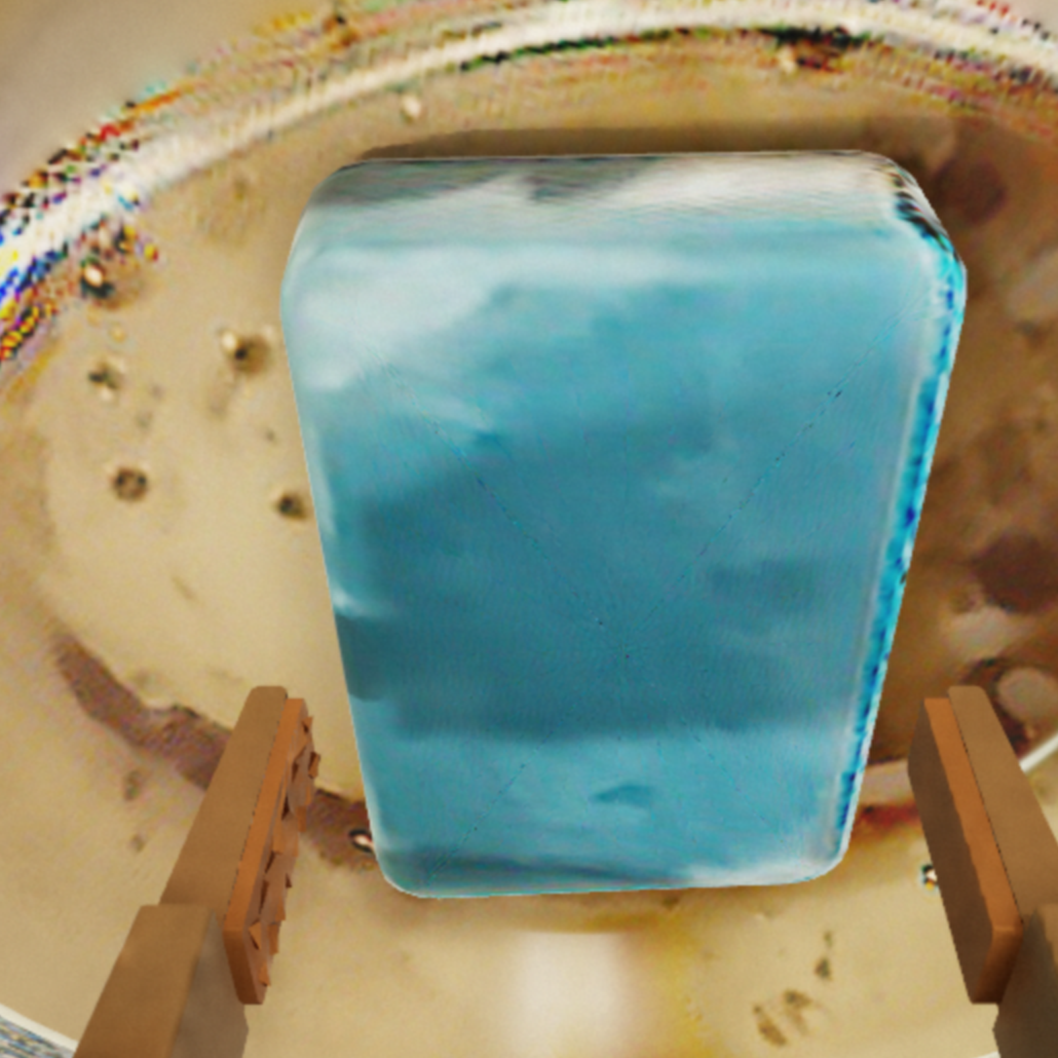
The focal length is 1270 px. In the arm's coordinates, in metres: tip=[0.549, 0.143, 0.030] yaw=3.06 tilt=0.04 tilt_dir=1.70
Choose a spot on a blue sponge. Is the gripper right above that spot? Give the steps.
Blue sponge: at (485, 401)
Going straight down, the gripper lands at: (614, 662)
Error right in the picture ≈ -0.015 m
Error up in the picture ≈ 0.039 m
Picture right, in the arm's axes = (cos(yaw), sin(yaw)) = (cos(3.06), sin(3.06)) = (-0.997, 0.082)
Picture up, in the arm's axes = (-sin(yaw), cos(yaw)) = (-0.082, -0.997)
Move = error right × picture right + error up × picture up = -0.015 × (-0.997, 0.082) + 0.039 × (-0.082, -0.997) = (0.012, -0.040) m
Target = tip + move = (0.549, 0.143) + (0.012, -0.040) = (0.561, 0.103) m
Distance to move = √(0.012² + (-0.040)²) = 0.042 m
Lined up (within 0.02 m)? 0.042 ≥ 0.02, so no
